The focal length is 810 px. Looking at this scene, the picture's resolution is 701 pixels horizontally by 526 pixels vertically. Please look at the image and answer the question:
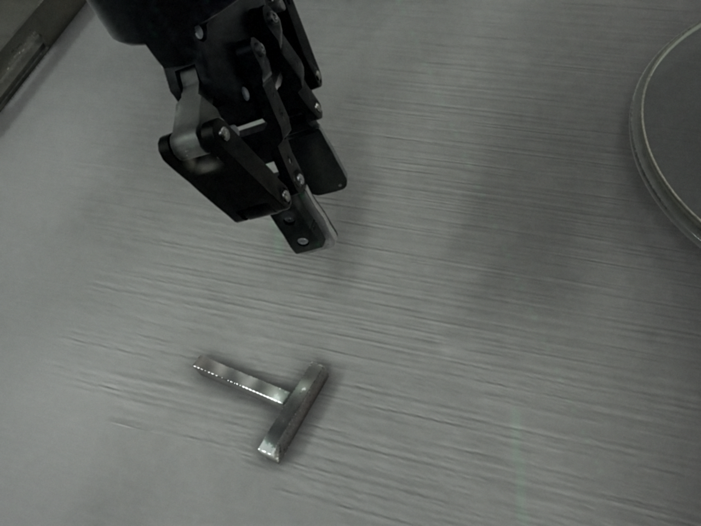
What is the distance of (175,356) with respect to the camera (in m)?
0.464

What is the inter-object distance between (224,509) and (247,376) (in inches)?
2.73

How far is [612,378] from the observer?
0.421 m

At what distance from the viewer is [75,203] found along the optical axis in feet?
1.801

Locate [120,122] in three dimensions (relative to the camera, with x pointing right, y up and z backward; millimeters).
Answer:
(-168, 102, -593)

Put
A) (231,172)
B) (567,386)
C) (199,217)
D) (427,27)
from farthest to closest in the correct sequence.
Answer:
(427,27) > (199,217) > (567,386) > (231,172)

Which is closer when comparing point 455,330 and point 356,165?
point 455,330

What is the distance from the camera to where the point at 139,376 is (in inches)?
18.06

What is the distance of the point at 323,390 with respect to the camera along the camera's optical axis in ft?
1.437

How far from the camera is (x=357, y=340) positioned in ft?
1.491

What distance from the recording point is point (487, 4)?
2.040ft

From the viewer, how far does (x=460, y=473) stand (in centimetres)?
40.0

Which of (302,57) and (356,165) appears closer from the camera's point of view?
(302,57)

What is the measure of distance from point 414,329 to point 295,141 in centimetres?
13.0

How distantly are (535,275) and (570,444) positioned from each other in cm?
10.4

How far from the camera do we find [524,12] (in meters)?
0.610

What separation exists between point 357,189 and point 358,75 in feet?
0.364

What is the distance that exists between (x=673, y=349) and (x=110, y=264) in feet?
1.097

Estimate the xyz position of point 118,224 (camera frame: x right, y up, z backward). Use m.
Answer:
(-0.152, 0.025, -0.532)

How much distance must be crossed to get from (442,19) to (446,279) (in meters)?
0.243

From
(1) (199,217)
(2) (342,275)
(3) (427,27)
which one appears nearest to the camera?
(2) (342,275)

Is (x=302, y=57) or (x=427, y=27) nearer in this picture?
(x=302, y=57)

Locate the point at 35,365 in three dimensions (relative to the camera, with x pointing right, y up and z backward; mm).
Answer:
(-182, -60, -472)
